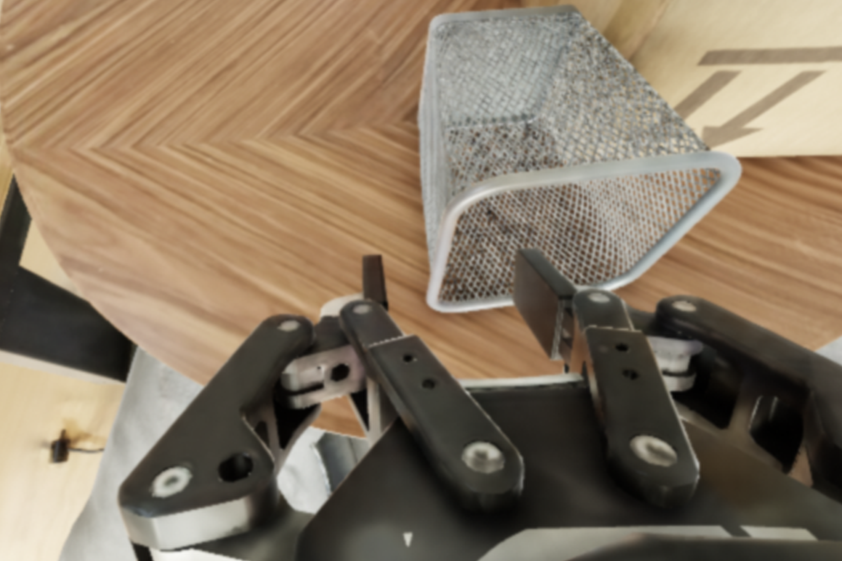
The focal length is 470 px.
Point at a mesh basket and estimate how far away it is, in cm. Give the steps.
Position in the image: (462, 95)
Endpoints: (420, 165), (703, 144)
Span in the image = √((703 − 420)² + (165 − 144)²) = 284 px
Physical span ≈ 10.4 cm
Distance = focal length × physical span ÷ span in the image = 470 × 10.4 ÷ 284 = 17.2 cm
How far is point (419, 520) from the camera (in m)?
0.068
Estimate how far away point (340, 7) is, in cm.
30.4
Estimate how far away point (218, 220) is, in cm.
24.8
